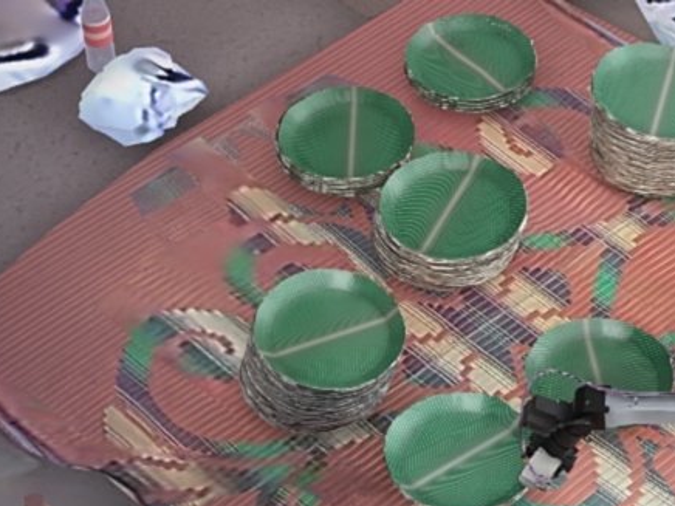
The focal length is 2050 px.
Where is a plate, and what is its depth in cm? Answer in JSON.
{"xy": [364, 135], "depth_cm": 482.6}
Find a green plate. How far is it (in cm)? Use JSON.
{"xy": [472, 454], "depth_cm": 426.4}
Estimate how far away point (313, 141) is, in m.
4.82
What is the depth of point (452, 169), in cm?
469.8
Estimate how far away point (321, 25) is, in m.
5.18
